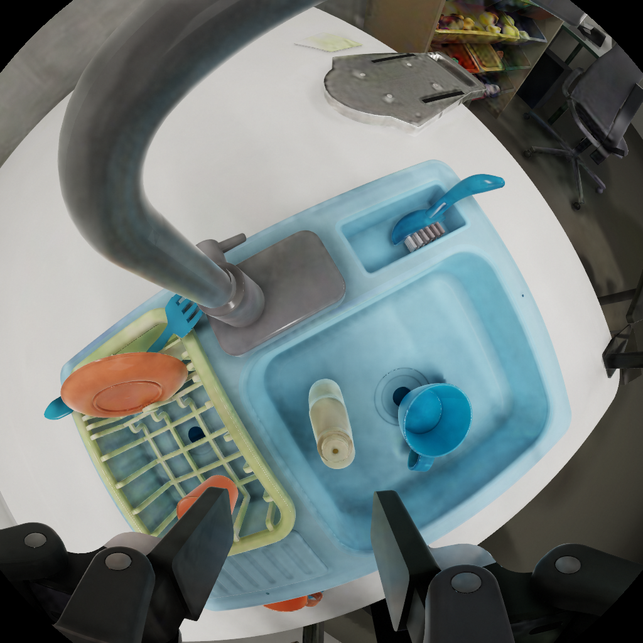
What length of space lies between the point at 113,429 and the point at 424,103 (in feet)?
1.69

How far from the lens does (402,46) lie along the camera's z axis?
565 millimetres

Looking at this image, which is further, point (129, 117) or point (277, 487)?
point (277, 487)

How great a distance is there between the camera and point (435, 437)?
0.21 metres

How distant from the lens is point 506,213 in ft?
0.95

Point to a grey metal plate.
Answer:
[390,79]

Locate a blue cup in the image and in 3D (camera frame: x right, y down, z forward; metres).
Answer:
(429,412), at (0.095, 0.080, 0.225)

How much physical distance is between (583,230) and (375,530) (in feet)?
6.33

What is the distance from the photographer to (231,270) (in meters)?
0.12

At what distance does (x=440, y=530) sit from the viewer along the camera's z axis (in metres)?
0.16

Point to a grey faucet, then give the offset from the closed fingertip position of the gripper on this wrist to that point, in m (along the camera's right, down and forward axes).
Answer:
(122,139), offset (-0.022, -0.084, -0.045)

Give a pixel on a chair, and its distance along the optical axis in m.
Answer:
(554, 152), 1.007 m

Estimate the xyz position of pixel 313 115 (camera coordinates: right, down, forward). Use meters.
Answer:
(-0.010, -0.273, 0.302)

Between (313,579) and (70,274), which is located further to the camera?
(70,274)

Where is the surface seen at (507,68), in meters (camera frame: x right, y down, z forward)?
(0.807, -1.096, 0.657)

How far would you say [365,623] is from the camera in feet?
2.80

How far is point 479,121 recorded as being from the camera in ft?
1.00

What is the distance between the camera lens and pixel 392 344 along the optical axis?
0.23m

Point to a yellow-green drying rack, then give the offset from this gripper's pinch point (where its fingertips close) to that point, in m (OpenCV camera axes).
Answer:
[186, 348], offset (-0.079, -0.042, 0.093)

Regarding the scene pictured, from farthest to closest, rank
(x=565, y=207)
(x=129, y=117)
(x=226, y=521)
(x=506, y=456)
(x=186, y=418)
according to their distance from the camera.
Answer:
(x=565, y=207) > (x=186, y=418) > (x=506, y=456) > (x=226, y=521) > (x=129, y=117)

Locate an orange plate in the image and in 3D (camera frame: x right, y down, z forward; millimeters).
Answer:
(153, 372), at (-103, 31, 149)

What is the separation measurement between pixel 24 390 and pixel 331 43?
2.598 ft

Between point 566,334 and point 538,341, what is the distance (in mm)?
186
